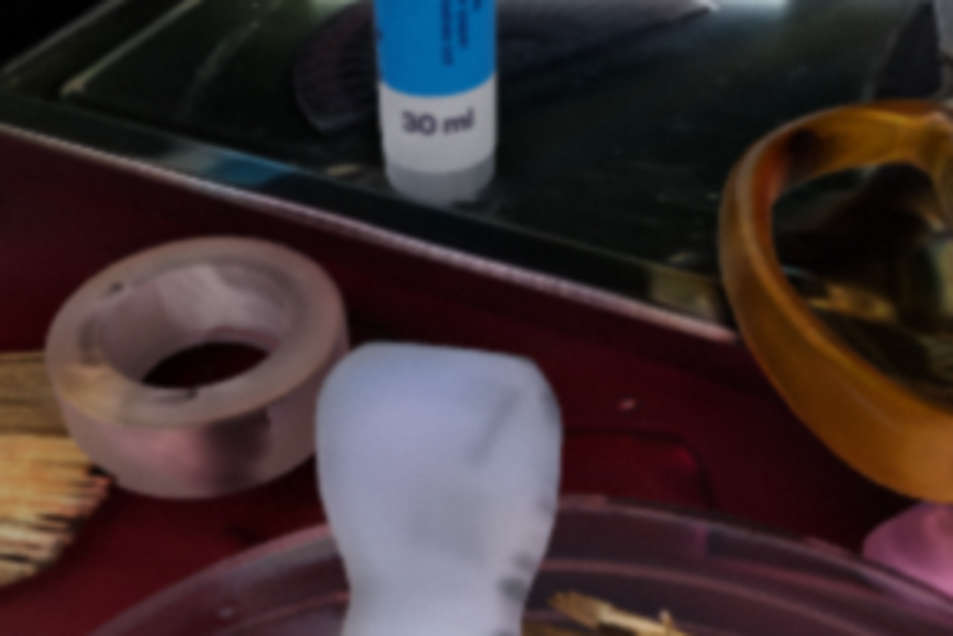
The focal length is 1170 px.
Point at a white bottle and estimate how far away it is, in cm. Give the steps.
Pixel: (394, 433)
Opposite edges: (320, 479), (556, 505)
Apparent size = sqrt((556 - 320)**2 + (505 - 479)**2) = 237 px
True size ~ 2.8 cm
Depth = focal length * true size / apparent size = 1170 * 2.8 / 237 = 13.8 cm
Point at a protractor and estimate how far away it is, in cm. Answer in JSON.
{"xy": [582, 21], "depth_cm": 27.3}
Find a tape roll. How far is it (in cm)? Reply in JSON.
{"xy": [103, 374], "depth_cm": 17.5}
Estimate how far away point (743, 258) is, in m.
0.156
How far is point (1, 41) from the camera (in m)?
0.277
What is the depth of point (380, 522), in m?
0.135
